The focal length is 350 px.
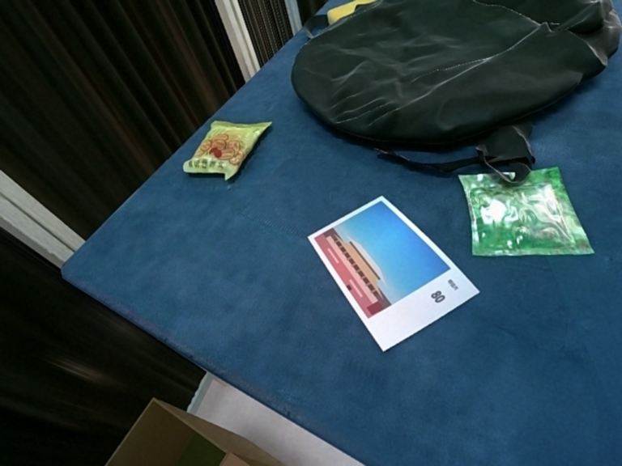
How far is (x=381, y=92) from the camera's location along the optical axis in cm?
42.2

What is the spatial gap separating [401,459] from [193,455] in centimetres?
59.5

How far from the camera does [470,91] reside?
14.46 inches

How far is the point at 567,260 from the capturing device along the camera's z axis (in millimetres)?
281

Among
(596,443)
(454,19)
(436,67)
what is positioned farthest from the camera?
(454,19)

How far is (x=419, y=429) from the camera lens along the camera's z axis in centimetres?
23.2

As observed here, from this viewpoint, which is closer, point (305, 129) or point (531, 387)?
point (531, 387)

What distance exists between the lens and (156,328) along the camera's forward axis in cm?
33.1

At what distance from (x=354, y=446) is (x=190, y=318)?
18.3cm

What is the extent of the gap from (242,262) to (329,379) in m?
0.149

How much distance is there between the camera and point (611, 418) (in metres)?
0.213

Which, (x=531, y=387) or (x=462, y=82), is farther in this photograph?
(x=462, y=82)

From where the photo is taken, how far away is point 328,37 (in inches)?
20.32

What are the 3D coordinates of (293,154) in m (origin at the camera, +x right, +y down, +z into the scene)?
(-0.023, -0.101, 0.449)

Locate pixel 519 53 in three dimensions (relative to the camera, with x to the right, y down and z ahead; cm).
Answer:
(23.1, -19.8, 38.3)

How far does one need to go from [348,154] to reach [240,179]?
14.0cm

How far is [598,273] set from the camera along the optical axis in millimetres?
269
